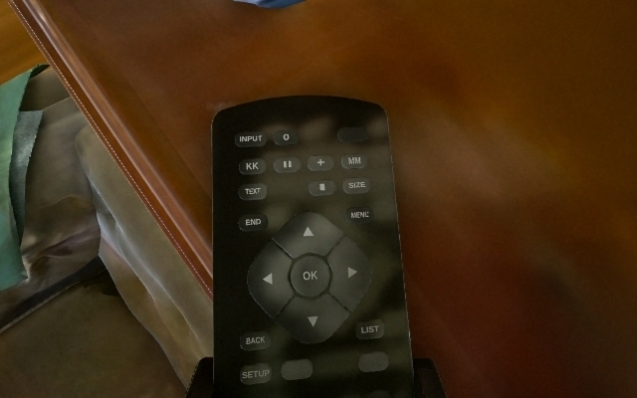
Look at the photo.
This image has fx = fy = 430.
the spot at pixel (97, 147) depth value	48.6 centimeters.
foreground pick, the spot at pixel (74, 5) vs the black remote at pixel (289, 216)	The black remote at pixel (289, 216).
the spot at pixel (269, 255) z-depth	11.8 centimeters.
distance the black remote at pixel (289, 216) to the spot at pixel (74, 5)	12.0 centimeters.
